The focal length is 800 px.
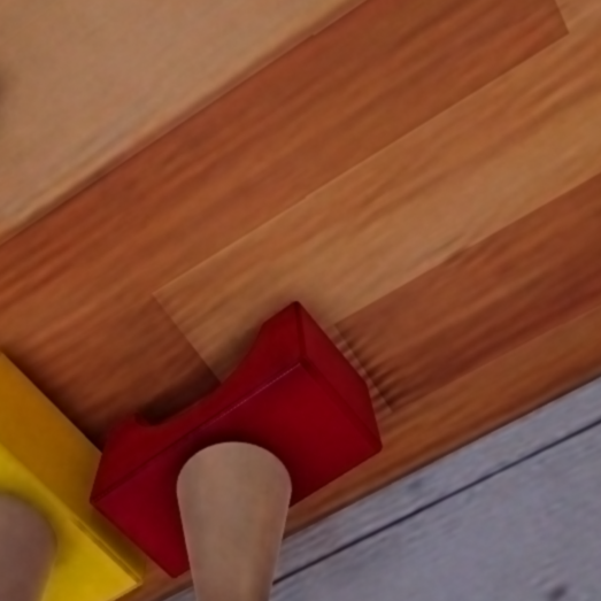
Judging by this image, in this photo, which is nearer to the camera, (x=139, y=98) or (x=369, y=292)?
(x=139, y=98)

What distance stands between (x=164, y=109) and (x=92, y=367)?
0.065 meters

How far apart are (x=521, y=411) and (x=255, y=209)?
0.284 ft

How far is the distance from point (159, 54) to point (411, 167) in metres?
0.059

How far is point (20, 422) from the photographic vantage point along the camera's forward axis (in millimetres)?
178

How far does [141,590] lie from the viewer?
0.223 m

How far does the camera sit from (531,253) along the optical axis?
0.614 ft

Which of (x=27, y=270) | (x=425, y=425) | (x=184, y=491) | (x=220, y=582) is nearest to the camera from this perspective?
(x=220, y=582)

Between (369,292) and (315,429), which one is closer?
(315,429)

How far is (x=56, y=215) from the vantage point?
0.579ft

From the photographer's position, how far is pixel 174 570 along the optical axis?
0.598 ft

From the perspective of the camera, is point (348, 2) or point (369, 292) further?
point (369, 292)

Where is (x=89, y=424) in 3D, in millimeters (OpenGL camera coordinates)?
(-54, -32, -199)

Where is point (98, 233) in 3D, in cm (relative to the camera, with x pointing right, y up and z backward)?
(-4.6, 1.5, -17.9)

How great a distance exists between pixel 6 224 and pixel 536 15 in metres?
0.120

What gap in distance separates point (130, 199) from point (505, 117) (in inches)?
3.25

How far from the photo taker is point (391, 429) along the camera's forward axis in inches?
8.08

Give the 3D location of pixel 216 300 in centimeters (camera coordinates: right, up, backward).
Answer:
(-2.0, 0.0, -18.7)

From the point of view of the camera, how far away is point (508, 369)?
7.87 inches

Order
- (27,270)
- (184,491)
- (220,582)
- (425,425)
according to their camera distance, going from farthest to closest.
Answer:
(425,425) > (27,270) > (184,491) > (220,582)

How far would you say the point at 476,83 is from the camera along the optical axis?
17.1 cm

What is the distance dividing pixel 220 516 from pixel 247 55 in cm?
9.2

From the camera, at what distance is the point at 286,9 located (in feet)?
0.532
